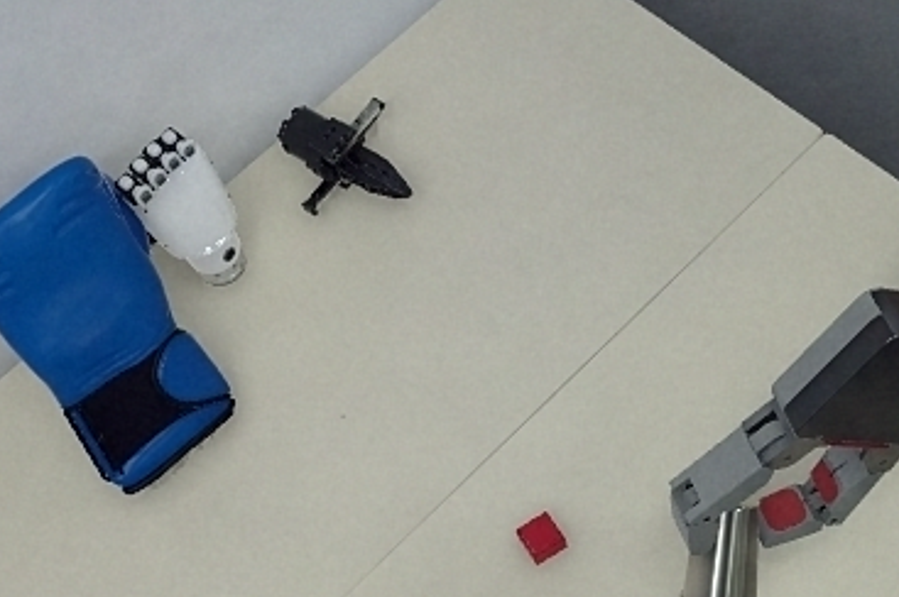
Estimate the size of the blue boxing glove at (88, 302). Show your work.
True size ~ 26.6 cm
Edge pixels: (9, 200), (197, 444)
Size in pixels = sqrt((197 - 9)**2 + (444 - 200)**2) = 308 px
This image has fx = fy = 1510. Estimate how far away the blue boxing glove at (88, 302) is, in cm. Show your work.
Distance from the camera = focal length * true size / size in pixels = 1510 * 26.6 / 308 = 130.4 cm
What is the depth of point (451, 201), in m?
1.447
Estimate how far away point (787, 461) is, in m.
1.047
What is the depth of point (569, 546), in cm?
128.6
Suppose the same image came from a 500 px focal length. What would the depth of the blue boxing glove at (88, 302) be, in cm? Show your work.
Distance from the camera = focal length * true size / size in pixels = 500 * 26.6 / 308 = 43.2 cm
